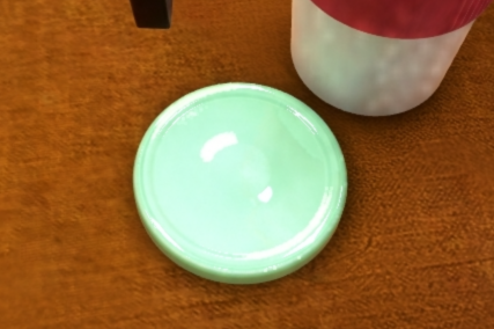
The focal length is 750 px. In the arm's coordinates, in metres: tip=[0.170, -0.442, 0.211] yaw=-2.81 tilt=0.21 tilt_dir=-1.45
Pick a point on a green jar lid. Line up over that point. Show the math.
Green jar lid: pixel (245, 213)
Where the gripper would land: (289, 231)
Error right in the picture ≈ -0.017 m
Error up in the picture ≈ 0.007 m
Picture right, in the arm's axes = (cos(yaw), sin(yaw)) = (cos(-2.81), sin(-2.81)) = (-0.946, -0.326)
Picture up, in the arm's axes = (-sin(yaw), cos(yaw)) = (0.326, -0.946)
Move = error right · picture right + error up · picture up = -0.017 · (-0.946, -0.326) + 0.007 · (0.326, -0.946) = (0.018, -0.001) m
Target = tip + move = (0.170, -0.442) + (0.018, -0.001) = (0.188, -0.443) m
Distance to move = √(0.018² + (-0.001)²) = 0.018 m
Lined up before the move (within 0.02 m)? 0.018 < 0.02, so yes
